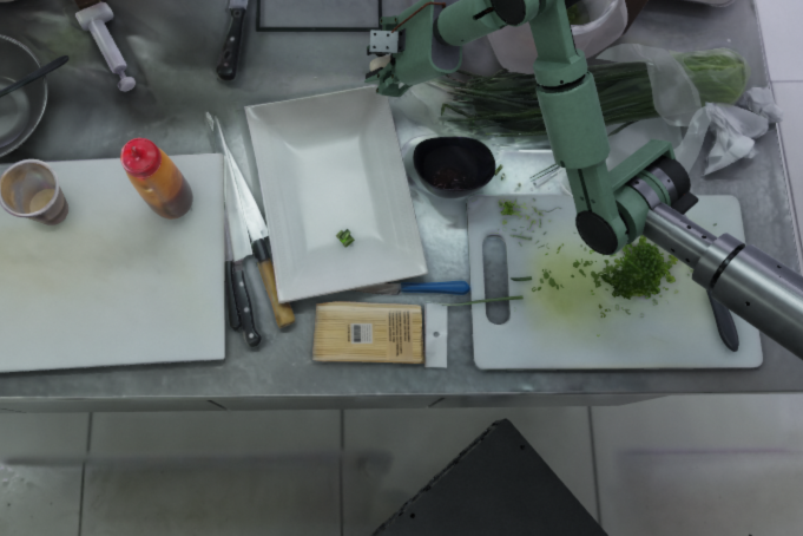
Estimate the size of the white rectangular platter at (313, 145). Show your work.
True span ≈ 29.7 cm
Edge pixels: (319, 94), (353, 289)
Span in the image = √((353 - 319)² + (289 - 94)²) = 198 px
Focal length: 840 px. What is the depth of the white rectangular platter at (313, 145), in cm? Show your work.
Depth = focal length · true span / span in the image = 840 · 29.7 / 198 = 126.0 cm
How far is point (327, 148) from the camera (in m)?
1.255
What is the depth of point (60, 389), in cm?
114.8
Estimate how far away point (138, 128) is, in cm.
126.5
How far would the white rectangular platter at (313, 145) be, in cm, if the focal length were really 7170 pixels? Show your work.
Depth = focal length · true span / span in the image = 7170 · 29.7 / 198 = 1075.5 cm
